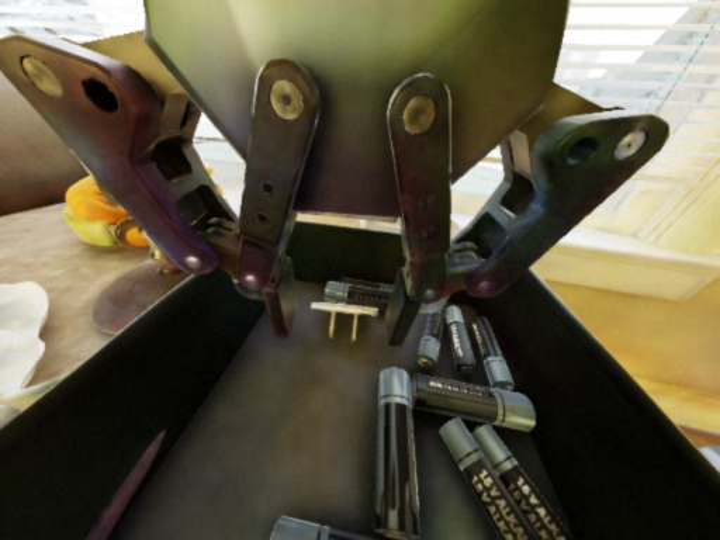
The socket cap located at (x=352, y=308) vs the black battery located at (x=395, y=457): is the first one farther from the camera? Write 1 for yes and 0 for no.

1

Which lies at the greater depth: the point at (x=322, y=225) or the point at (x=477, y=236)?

The point at (x=322, y=225).

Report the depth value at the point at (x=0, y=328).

Looks like 11.3cm.

